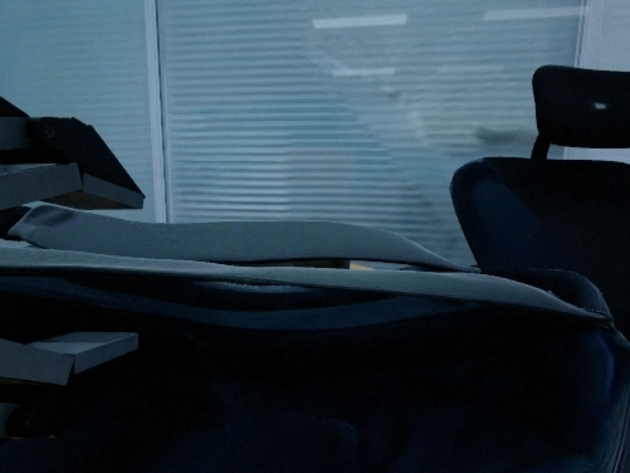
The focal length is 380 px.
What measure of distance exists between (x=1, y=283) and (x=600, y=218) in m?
0.947

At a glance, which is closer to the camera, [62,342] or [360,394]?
[62,342]

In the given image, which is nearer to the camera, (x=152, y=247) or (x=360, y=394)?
(x=360, y=394)

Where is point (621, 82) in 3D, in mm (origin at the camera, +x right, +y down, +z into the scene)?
(568, -285, 699)

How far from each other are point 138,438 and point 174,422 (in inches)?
0.65

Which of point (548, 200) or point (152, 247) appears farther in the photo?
point (548, 200)

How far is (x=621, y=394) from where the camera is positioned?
145mm

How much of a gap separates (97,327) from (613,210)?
0.925m

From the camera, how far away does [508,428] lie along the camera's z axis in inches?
5.80

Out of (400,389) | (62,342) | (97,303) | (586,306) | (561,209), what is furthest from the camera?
(561,209)

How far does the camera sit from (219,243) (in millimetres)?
320

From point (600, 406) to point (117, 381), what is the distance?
0.224 m

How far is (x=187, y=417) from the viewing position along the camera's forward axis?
0.602ft

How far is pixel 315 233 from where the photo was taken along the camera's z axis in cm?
33.0

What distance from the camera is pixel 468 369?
0.591 feet

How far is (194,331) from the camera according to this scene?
0.265 meters

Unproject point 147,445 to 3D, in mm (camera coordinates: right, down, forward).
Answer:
(-73, 91, 163)

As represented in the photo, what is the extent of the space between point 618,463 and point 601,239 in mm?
778

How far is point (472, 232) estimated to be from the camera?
67.4 centimetres

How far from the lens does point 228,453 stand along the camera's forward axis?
0.540 ft

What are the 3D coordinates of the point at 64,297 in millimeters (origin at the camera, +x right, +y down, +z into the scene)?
(-188, 46, 283)

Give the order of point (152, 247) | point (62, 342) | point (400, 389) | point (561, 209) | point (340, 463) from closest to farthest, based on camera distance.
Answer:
point (62, 342) < point (340, 463) < point (400, 389) < point (152, 247) < point (561, 209)

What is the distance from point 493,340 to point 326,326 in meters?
0.114
